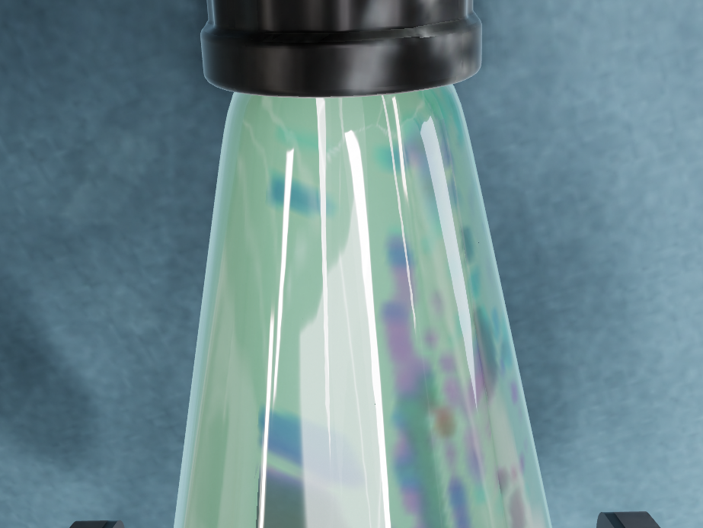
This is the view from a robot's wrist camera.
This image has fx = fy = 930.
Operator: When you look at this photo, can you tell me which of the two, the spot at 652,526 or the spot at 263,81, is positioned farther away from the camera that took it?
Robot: The spot at 652,526 is deeper.
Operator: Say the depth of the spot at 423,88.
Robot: Its depth is about 10.0 centimeters.
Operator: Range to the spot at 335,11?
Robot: Estimated at 9.5 centimeters.
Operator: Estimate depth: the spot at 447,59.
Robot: The depth is 10.1 centimeters.
